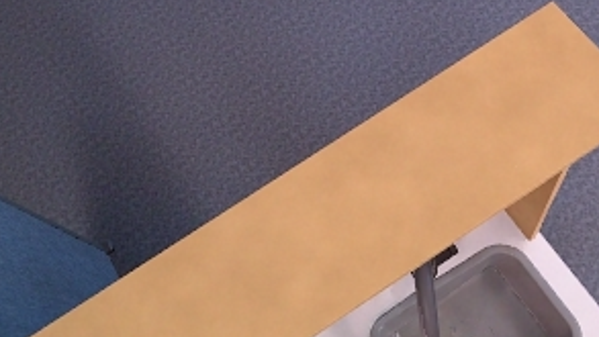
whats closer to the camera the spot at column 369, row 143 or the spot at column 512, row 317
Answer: Checking the spot at column 369, row 143 against the spot at column 512, row 317, the one with less depth is the spot at column 369, row 143.
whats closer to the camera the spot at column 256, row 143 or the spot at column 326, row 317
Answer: Checking the spot at column 256, row 143 against the spot at column 326, row 317, the one with less depth is the spot at column 326, row 317.
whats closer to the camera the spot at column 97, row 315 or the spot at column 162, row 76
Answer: Checking the spot at column 97, row 315 against the spot at column 162, row 76, the one with less depth is the spot at column 97, row 315.
